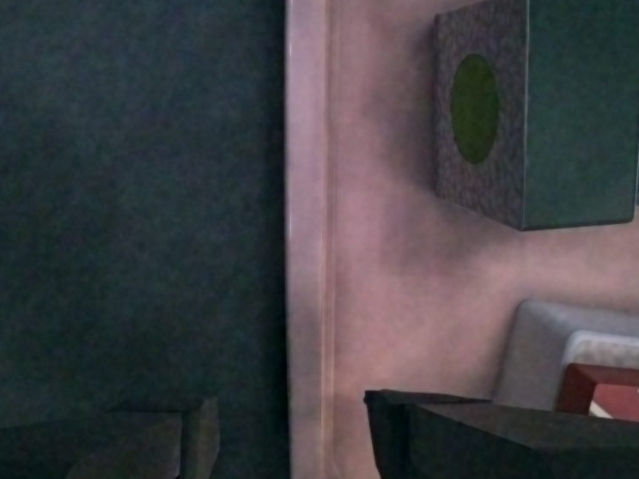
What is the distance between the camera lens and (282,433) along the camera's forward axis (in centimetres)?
14.9

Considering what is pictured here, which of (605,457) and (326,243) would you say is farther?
(326,243)

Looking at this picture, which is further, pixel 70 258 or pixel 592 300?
pixel 592 300

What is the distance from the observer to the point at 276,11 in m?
0.128

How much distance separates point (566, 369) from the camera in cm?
13.0

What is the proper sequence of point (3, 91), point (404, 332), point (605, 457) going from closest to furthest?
point (605, 457) → point (3, 91) → point (404, 332)

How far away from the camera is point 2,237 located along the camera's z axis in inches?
5.00

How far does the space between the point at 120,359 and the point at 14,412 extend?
0.080ft

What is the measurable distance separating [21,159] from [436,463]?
9.3 cm

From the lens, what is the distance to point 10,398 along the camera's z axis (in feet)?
0.442

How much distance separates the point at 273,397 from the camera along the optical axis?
0.147 metres

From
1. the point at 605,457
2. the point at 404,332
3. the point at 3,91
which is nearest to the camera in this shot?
the point at 605,457

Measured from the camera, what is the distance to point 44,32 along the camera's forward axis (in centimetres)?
12.0

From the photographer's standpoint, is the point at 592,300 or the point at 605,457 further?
the point at 592,300

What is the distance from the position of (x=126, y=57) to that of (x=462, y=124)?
6.6cm

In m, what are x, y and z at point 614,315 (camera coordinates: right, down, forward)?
(0.066, 0.017, 0.150)

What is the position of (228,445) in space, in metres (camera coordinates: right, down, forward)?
(-0.020, 0.046, 0.147)

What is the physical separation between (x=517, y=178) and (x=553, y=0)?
0.027m

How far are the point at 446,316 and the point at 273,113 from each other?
5.9 centimetres

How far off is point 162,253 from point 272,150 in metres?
0.031

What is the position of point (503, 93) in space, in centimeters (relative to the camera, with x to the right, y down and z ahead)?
(3.0, -2.4, 10.7)

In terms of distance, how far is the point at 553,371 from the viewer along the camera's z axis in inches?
5.30

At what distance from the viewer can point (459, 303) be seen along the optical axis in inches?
5.85
